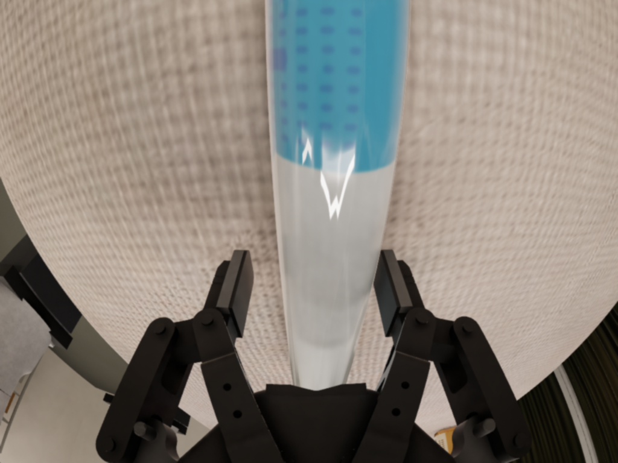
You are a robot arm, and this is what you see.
Question: Depth to the point at column 167, row 283, please.
A: 27.4 cm
B: 17.8 cm
Answer: B: 17.8 cm

Question: Depth to the point at column 429, row 390, please.
A: 82.2 cm
B: 17.3 cm
C: 29.1 cm
D: 48.9 cm
Answer: C: 29.1 cm

Question: Depth to the point at column 612, row 228, please.
A: 29.2 cm
B: 63.7 cm
C: 6.1 cm
D: 13.4 cm
Answer: D: 13.4 cm

Question: Depth to the point at column 568, row 319, please.
A: 20.9 cm
B: 10.2 cm
Answer: A: 20.9 cm

Question: Depth to the point at column 310, row 400, please.
A: 7.0 cm
B: 3.7 cm
Answer: A: 7.0 cm

Question: Depth to the point at column 364, row 413, please.
A: 6.6 cm
B: 2.3 cm
C: 3.9 cm
Answer: A: 6.6 cm

Question: Between the point at column 364, row 413 and the point at column 429, row 390, how far is it?
A: 50.1 cm
B: 18.9 cm
C: 81.7 cm
D: 30.8 cm
Answer: D: 30.8 cm

Question: distance camera the point at column 446, row 178
A: 25.2 cm
B: 12.4 cm
Answer: B: 12.4 cm

